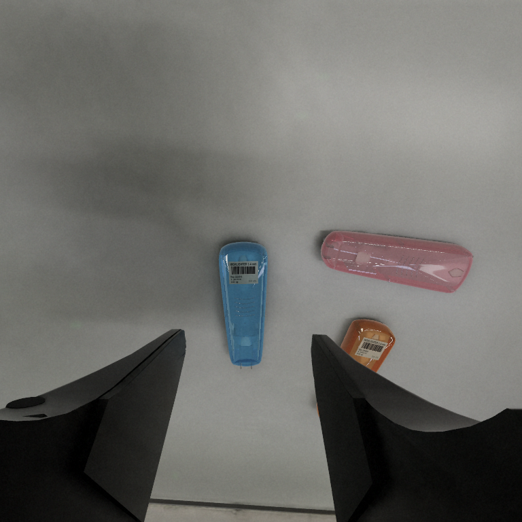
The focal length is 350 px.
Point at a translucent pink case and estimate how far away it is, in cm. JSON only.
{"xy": [400, 252], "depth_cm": 19.5}
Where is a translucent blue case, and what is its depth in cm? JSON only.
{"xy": [238, 315], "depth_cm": 21.2}
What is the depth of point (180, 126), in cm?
17.9
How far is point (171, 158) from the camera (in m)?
0.185
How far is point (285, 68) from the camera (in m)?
0.168
